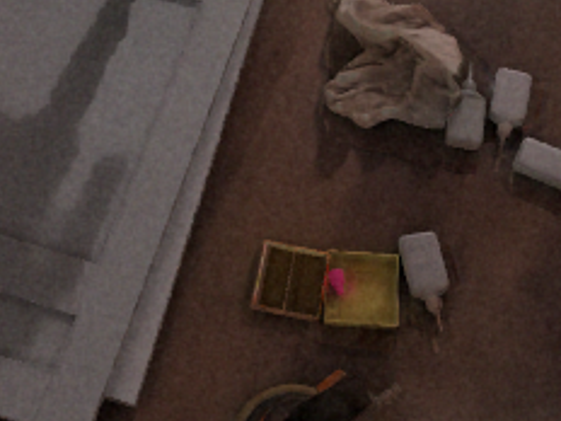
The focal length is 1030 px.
Camera distance of the dirty rag at column 376, row 88? In mm, please.
1137 millimeters.

What depth does the camera see the yellow box at column 288, row 284 at? In mm, please.
1047 millimeters.

please estimate depth for the white cabinet door at column 59, row 102
In mm, please.
1100 millimeters.

Could you check if the spot at column 194, row 277 is closer to the camera than 400 millimeters? True or false?
False.

How far is the spot at column 293, row 359 away from the white cabinet door at column 59, row 102? In mm, please.
368 millimeters.

What's the camera's distance to the spot at column 371, row 25? In mm, please.
1134 millimeters.

What's the depth to the spot at column 13, row 385? In mm, please.
977 millimeters.

How much distance separates the camera from the spot at column 460, row 366? In mm, please.
1037 millimeters.

